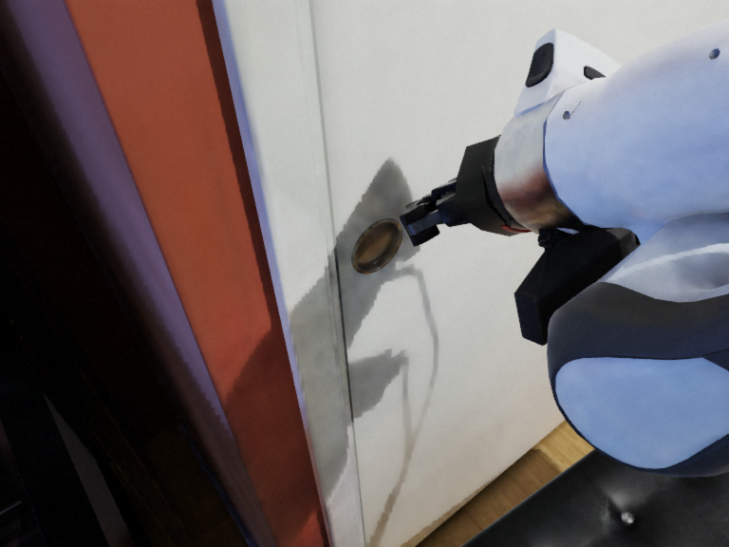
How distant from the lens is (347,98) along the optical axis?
443 mm

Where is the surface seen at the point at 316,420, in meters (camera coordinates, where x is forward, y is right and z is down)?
(0.634, -0.052, 0.158)

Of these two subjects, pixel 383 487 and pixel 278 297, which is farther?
pixel 383 487

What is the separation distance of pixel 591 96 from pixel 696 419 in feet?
0.566

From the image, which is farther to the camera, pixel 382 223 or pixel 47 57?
pixel 382 223

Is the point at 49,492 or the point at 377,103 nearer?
the point at 377,103

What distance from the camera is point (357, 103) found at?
45.2 cm

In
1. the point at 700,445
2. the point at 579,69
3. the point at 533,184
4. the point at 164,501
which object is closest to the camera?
the point at 700,445

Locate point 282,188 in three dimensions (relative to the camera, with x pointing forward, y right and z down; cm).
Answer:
(41.8, -5.8, -6.0)

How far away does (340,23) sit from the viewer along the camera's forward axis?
0.402 m

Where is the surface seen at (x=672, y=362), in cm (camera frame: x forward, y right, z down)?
(23.4, 12.3, 3.5)

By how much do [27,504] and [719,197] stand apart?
1.960 feet

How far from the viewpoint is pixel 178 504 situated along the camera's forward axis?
134.6 centimetres

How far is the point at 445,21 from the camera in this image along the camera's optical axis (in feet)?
1.512

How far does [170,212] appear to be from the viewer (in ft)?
1.275

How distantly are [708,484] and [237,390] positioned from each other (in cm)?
70.8

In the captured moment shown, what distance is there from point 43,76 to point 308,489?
21.64 inches

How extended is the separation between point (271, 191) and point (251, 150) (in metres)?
0.037

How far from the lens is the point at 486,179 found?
0.398 meters

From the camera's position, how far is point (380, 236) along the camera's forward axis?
0.576 m

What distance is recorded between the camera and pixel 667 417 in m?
0.244

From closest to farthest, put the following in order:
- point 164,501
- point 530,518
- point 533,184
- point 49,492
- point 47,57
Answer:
point 533,184 → point 47,57 → point 49,492 → point 530,518 → point 164,501

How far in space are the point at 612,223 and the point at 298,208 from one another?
0.217 metres
